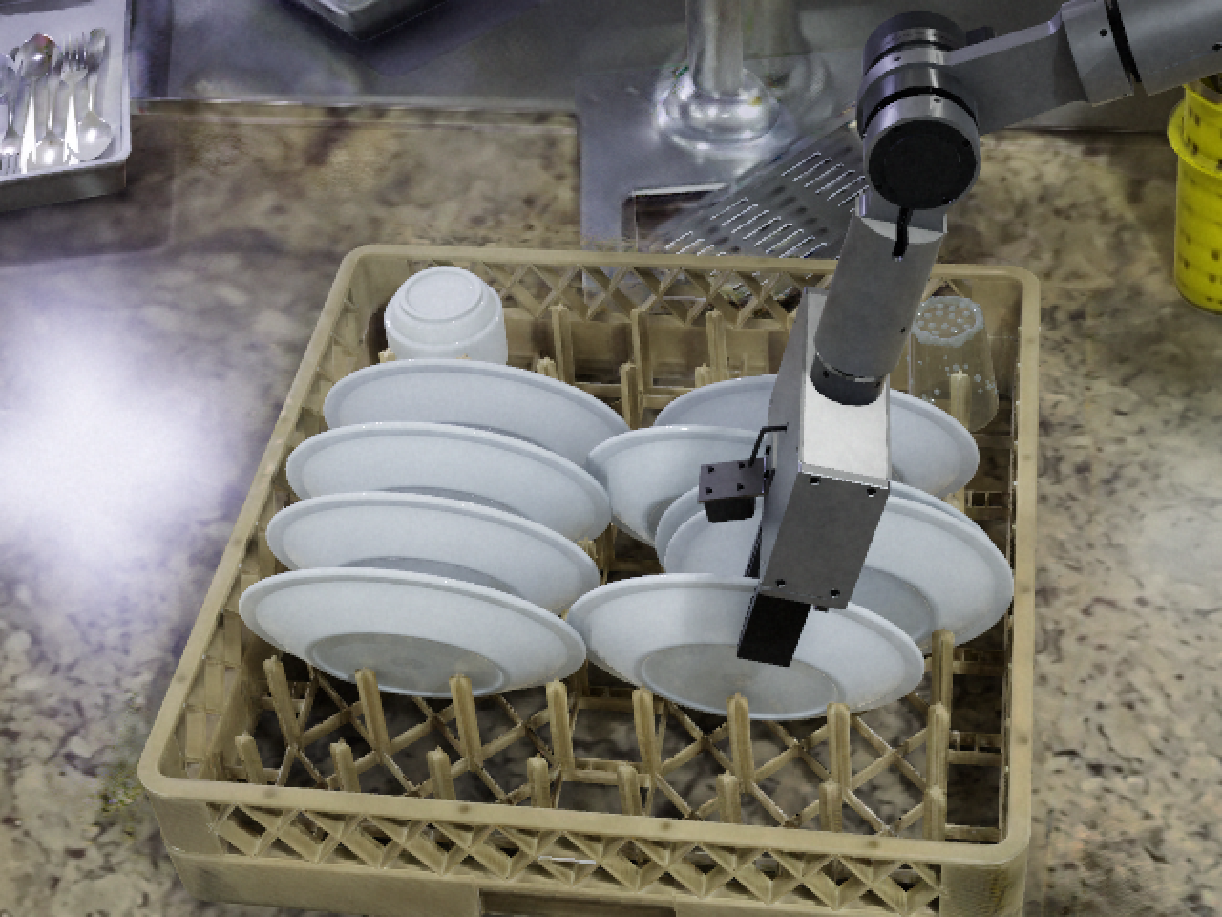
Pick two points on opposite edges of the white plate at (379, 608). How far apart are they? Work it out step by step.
True size ≈ 20.3 cm
Edges: (238, 609), (585, 659)
Size in the image = sqrt((585 - 238)^2 + (659 - 609)^2) = 351 px
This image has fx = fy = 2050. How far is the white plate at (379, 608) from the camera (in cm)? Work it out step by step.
Depth = focal length * true size / size in the image = 2050 * 20.3 / 351 = 118.6 cm
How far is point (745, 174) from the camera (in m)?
1.633
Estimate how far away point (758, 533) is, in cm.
109.1
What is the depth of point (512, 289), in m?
1.485
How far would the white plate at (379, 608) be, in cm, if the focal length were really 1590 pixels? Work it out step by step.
Depth = focal length * true size / size in the image = 1590 * 20.3 / 351 = 92.0 cm
